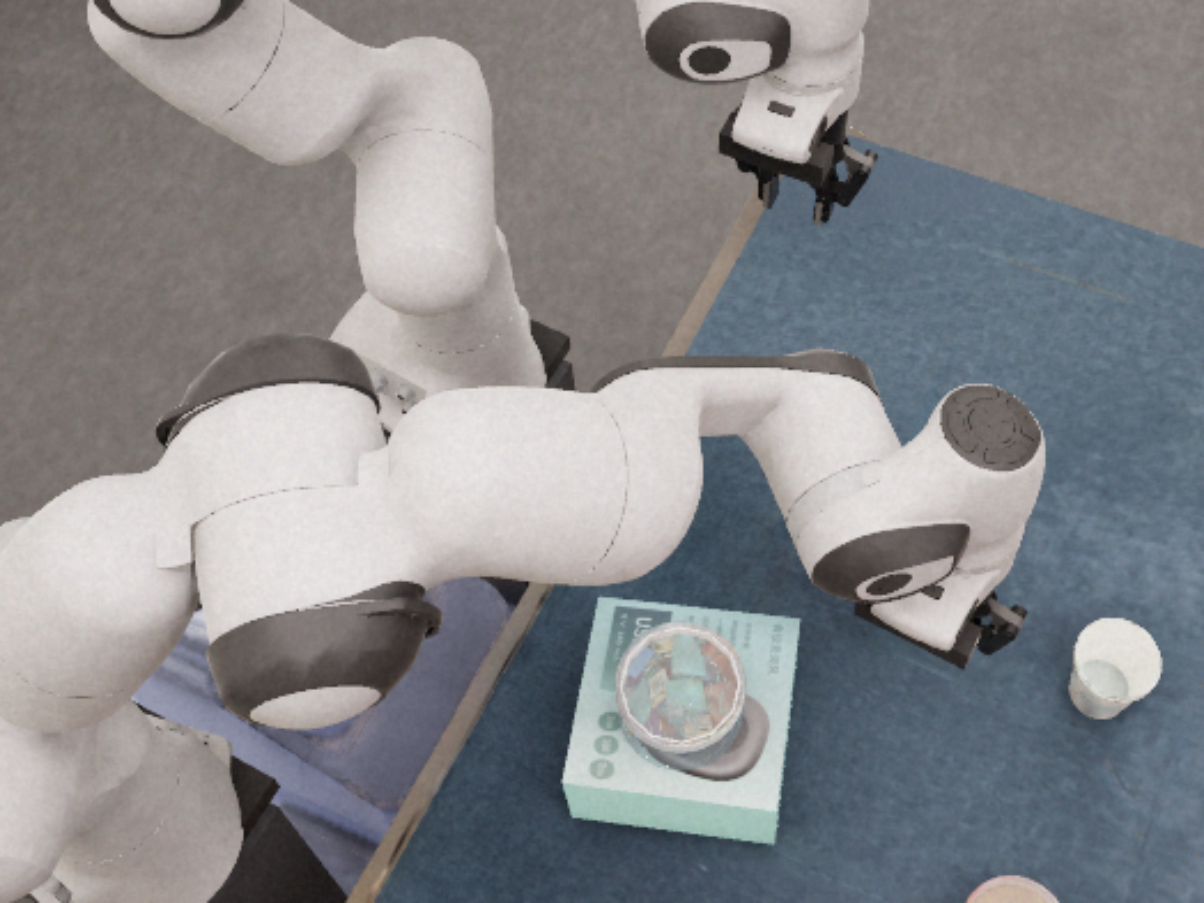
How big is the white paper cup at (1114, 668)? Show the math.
Physical size ≈ 8.6 cm
Endpoints: (1114, 618), (1114, 716)
Apparent size = 716 − 618 = 98 px
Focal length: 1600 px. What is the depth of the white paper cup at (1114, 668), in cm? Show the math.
Depth = focal length × physical size ÷ apparent size = 1600 × 8.6 ÷ 98 = 140.4 cm
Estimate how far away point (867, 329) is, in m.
1.65
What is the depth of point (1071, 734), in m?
1.41
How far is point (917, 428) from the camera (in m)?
1.58
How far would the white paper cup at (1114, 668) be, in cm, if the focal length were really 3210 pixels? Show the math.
Depth = focal length × physical size ÷ apparent size = 3210 × 8.6 ÷ 98 = 281.7 cm
